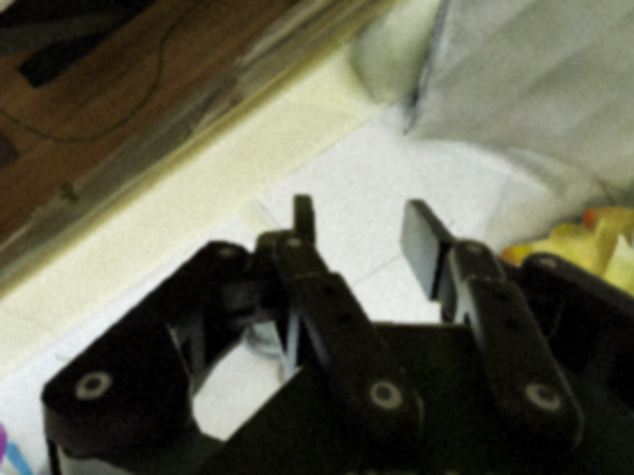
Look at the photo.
Determine whether the spot at column 552, row 150 is positioned at a distance of less than 20 inches from the camera. (Y/N)
Y
Is the spot at column 614, row 99 nearer to the camera than the spot at column 306, row 226, or the other way round? Answer in a sentence.
The spot at column 306, row 226 is closer to the camera.
depth of the spot at column 187, row 56
Tell me briefly.
Depth: 42.1 inches.
Which is more close to camera, the spot at column 109, row 437 or the spot at column 230, row 161? Answer in a sentence.
The spot at column 109, row 437 is nearer.
Straight-line distance, the spot at column 230, row 161 to the spot at column 552, row 150? Tell me briefly.
Roughly 9.1 inches.
How far does the spot at column 382, row 446 lie from the point of view of this shot? Answer in a sentence.
The camera is 2.8 inches from the spot at column 382, row 446.
Measure how far the spot at column 382, row 446 and the spot at column 109, row 437 are from each other. Tell me briefly.
~1.7 inches
